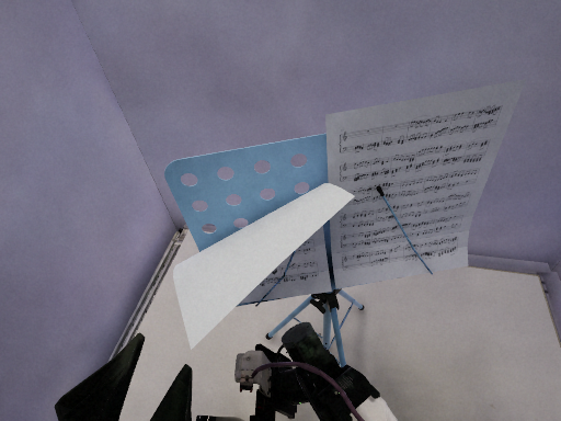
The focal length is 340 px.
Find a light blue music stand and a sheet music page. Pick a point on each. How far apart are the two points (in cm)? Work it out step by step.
Light blue music stand: pixel (249, 190), depth ≈ 41.9 cm
Sheet music page: pixel (239, 265), depth ≈ 35.8 cm
Gap in the image plane ≈ 8.2 cm
Depth gap = 41.9 − 35.8 = 6.1 cm
Total distance = √(gap in the image plane² + depth gap²) = √(8.2² + 6.1²) = 10.2 cm
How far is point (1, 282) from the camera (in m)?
0.64
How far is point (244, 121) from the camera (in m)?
0.88
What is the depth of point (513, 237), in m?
0.98
